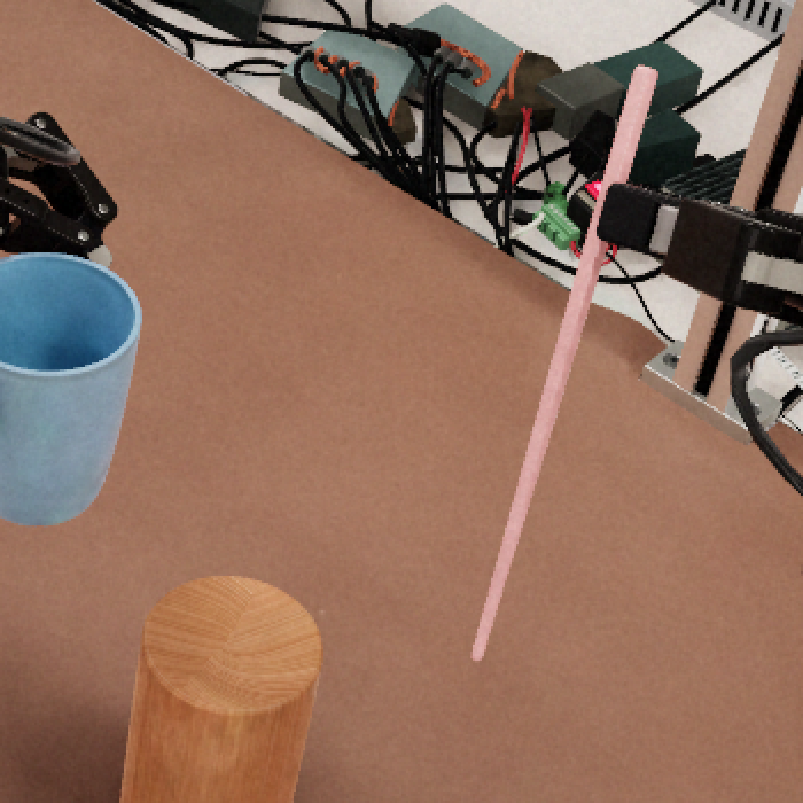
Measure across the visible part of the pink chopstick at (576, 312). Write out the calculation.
Real size ≈ 22.7 cm
Endpoints: (478, 660), (647, 66)
Size in pixels = sqrt((647 - 478)^2 + (660 - 66)^2) = 618 px
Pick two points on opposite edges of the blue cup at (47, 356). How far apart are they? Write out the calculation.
Real size ≈ 11.9 cm
Endpoints: (47, 252), (47, 525)
Size in pixels = 525 - 252 = 273 px
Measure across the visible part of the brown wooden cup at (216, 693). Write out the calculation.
Real size ≈ 8.0 cm
Endpoints: (135, 683), (314, 706)
Size in pixels = sqrt((314 - 135)^2 + (706 - 683)^2) = 180 px
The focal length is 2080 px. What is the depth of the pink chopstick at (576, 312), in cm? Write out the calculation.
Depth = focal length * real size / size in pixels = 2080 * 22.7 / 618 = 76.4 cm
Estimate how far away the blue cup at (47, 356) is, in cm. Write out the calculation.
Depth = focal length * real size / size in pixels = 2080 * 11.9 / 273 = 90.7 cm
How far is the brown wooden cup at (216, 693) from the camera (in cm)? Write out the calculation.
Depth = focal length * real size / size in pixels = 2080 * 8.0 / 180 = 92.4 cm
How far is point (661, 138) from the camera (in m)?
1.470
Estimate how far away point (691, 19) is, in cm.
169.7
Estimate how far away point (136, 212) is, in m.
1.369
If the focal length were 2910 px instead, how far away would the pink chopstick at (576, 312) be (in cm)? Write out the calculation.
Depth = focal length * real size / size in pixels = 2910 * 22.7 / 618 = 106.9 cm
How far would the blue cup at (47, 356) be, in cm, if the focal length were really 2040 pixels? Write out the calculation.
Depth = focal length * real size / size in pixels = 2040 * 11.9 / 273 = 88.9 cm
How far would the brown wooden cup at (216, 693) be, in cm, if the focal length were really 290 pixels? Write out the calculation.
Depth = focal length * real size / size in pixels = 290 * 8.0 / 180 = 12.9 cm
